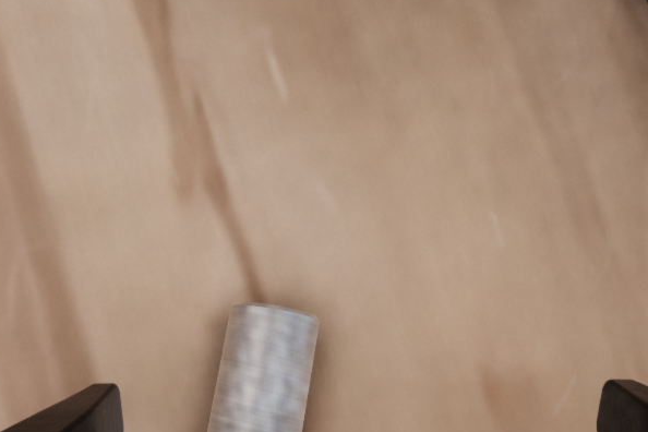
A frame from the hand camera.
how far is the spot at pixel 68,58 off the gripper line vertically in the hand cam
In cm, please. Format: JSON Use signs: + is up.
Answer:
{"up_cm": 5.7}
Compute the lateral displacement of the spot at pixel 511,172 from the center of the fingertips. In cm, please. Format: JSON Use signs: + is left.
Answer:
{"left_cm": -4.6}
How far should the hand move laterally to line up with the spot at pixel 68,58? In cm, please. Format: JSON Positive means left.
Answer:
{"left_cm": 7.6}
